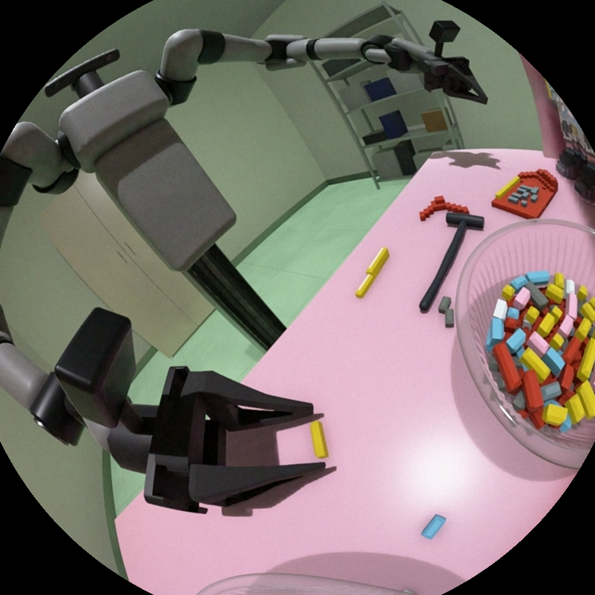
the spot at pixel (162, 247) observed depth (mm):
339
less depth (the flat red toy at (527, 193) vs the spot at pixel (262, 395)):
spot at pixel (262, 395)
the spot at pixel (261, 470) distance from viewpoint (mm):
97
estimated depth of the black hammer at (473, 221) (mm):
196
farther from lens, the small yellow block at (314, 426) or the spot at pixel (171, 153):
spot at pixel (171, 153)
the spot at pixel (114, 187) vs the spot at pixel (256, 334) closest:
spot at pixel (114, 187)
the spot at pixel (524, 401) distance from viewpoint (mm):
70
